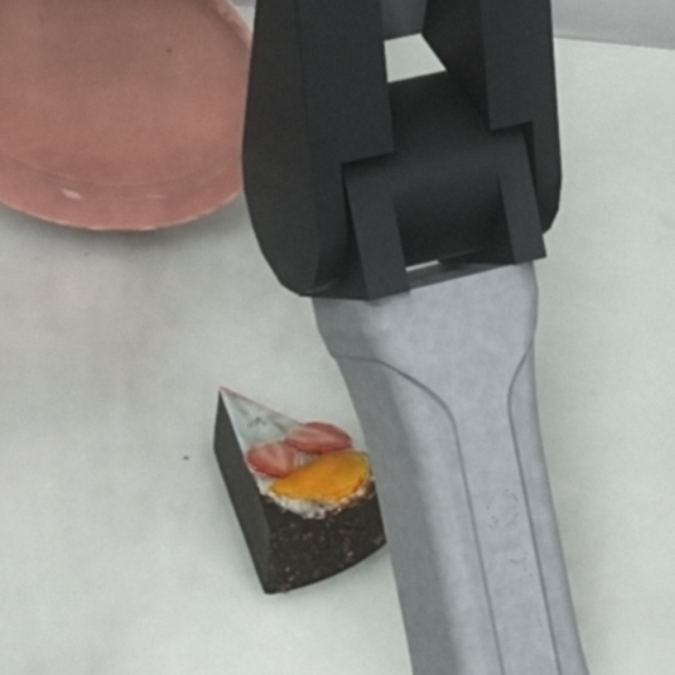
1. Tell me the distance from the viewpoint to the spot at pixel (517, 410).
0.88 m
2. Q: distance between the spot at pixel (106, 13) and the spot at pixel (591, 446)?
0.32 m
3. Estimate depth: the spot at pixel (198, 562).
1.23 m
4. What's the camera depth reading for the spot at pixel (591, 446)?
1.31 m
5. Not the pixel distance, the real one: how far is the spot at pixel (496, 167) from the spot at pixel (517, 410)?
0.08 m
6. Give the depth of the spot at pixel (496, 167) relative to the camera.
0.87 m
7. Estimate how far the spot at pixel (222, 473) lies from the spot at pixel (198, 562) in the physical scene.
0.06 m
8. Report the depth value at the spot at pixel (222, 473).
1.27 m
